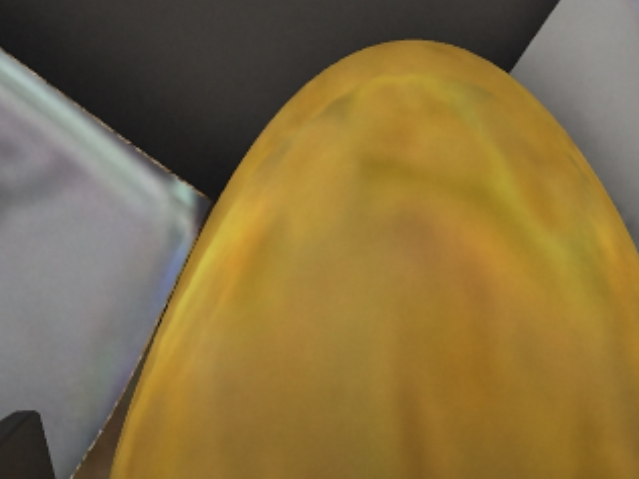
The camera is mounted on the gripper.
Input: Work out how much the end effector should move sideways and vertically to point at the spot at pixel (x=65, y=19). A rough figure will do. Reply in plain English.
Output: Correction is 5 cm left and 4 cm up.
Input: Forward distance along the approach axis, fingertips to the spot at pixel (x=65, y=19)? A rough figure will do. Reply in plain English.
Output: That'd be 6 cm.
